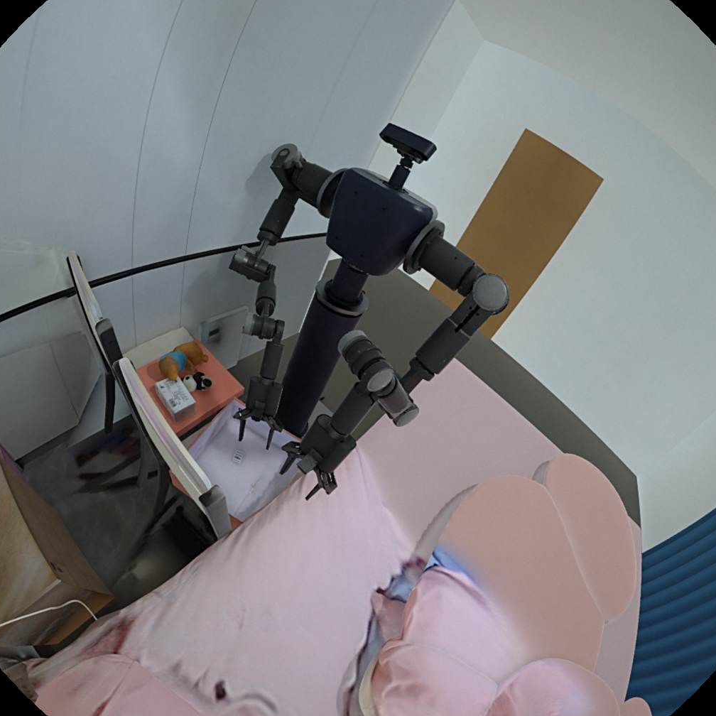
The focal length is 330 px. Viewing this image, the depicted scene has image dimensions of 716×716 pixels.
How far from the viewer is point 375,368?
51.6 cm

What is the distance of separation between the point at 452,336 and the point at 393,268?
0.301 metres

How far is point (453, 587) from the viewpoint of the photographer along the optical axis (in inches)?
24.88

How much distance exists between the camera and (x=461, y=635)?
53.5 centimetres

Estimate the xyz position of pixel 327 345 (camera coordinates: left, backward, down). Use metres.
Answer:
(0.103, -1.107, -0.042)

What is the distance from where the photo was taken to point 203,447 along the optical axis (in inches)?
36.01

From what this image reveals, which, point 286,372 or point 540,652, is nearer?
point 540,652

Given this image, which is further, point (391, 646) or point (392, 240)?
point (392, 240)

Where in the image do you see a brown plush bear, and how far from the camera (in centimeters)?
[180, 359], 95.7 centimeters

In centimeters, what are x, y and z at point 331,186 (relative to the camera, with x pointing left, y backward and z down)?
(7.8, -86.9, -50.4)

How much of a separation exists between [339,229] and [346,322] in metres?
0.303

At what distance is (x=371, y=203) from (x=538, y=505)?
3.552ft

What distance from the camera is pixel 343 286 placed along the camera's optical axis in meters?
1.000

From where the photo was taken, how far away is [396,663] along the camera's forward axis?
0.473 metres

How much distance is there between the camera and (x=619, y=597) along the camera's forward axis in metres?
0.716

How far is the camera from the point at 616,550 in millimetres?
854

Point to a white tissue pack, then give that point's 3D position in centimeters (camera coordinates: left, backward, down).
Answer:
(180, 410), at (54.4, -89.0, 16.2)

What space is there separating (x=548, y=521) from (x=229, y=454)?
1.073 m

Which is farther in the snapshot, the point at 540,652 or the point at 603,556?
the point at 603,556
